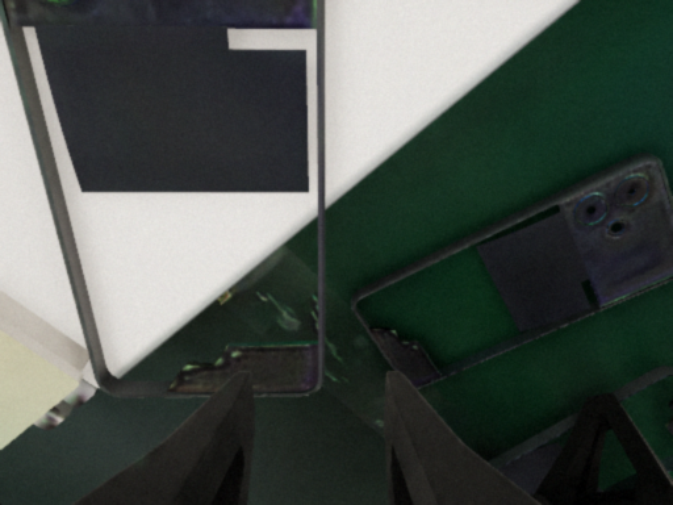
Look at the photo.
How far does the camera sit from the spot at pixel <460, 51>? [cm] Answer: The distance between the lens and the spot at pixel <460, 51> is 14.4 cm.
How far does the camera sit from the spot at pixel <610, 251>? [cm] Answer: The distance between the lens and the spot at pixel <610, 251> is 28.6 cm.
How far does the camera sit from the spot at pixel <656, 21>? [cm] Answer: The distance between the lens and the spot at pixel <656, 21> is 23.8 cm.
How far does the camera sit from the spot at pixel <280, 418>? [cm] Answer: The distance between the lens and the spot at pixel <280, 418> is 34.8 cm.
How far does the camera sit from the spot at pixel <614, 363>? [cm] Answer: The distance between the lens and the spot at pixel <614, 363> is 33.2 cm.
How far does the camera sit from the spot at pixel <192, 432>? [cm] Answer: The distance between the lens and the spot at pixel <192, 432> is 8.4 cm.
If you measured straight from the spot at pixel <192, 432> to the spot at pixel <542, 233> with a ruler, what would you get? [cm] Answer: The straight-line distance between the spot at pixel <192, 432> and the spot at pixel <542, 233> is 23.6 cm.
